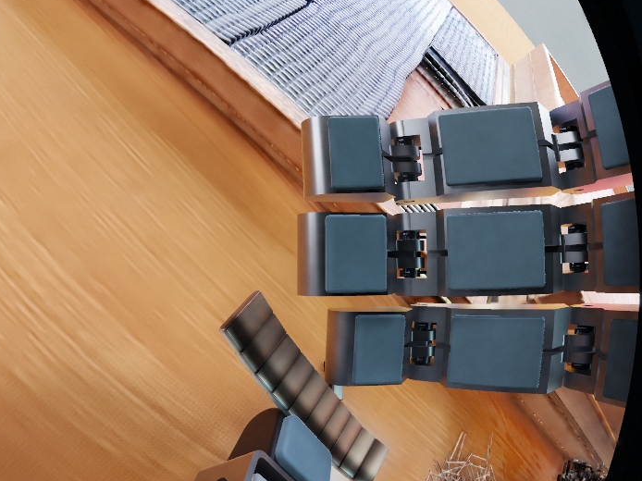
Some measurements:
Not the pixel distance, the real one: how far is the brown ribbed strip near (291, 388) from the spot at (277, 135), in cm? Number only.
11.2
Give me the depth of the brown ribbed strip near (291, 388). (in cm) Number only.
10.4
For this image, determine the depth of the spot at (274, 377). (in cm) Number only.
10.0
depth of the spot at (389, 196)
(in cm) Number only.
11.7
